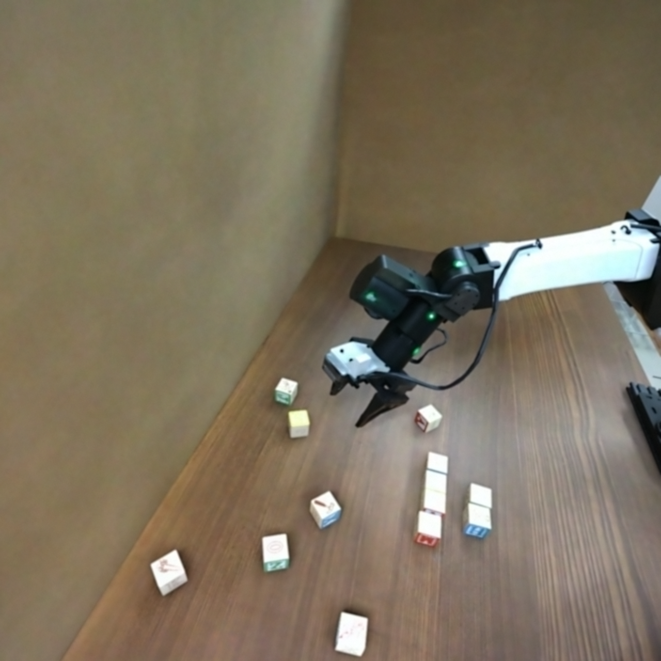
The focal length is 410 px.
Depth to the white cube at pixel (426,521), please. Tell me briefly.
Around 0.556 m.

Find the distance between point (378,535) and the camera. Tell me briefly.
0.566 m.

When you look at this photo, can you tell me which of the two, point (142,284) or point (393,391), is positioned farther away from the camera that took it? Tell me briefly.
Point (393,391), I'd say.

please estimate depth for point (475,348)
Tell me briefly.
Close to 0.902 m.

